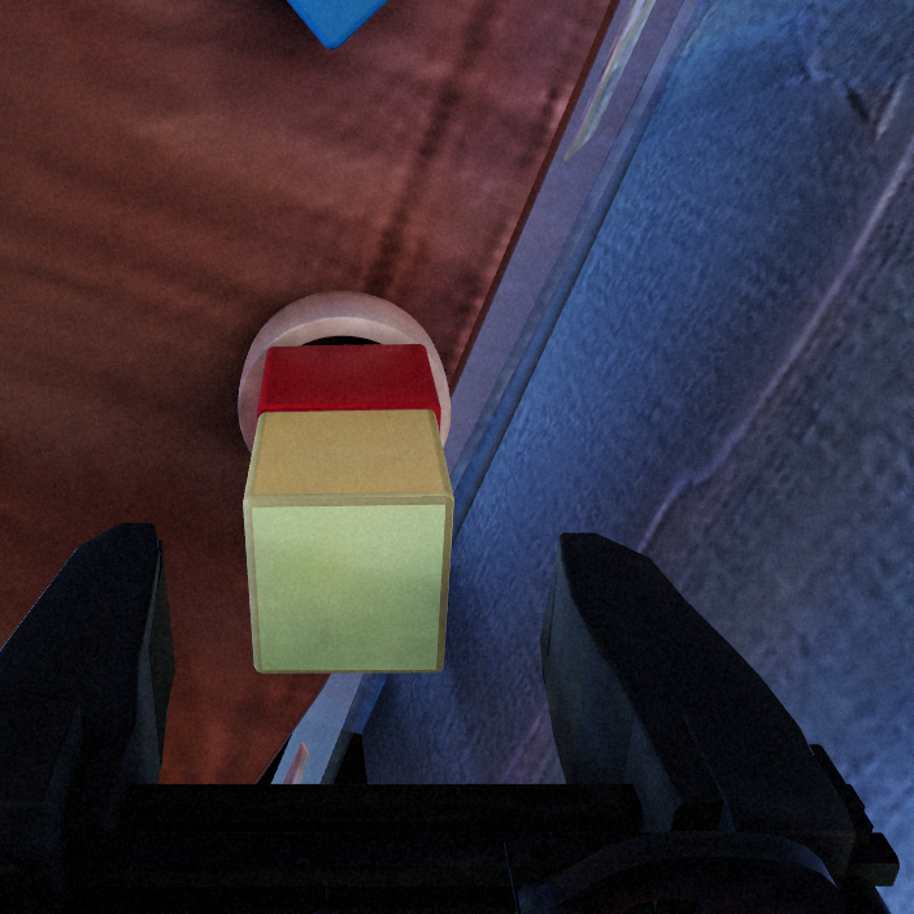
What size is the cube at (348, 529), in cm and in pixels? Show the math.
Actual size ≈ 4.0 cm
Opposite edges: (347, 410), (351, 673)
Size in the image = √((351 − 347)² + (673 − 410)²) = 263 px
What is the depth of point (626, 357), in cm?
40.2
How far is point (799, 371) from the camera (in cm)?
30.9
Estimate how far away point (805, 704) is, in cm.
27.7
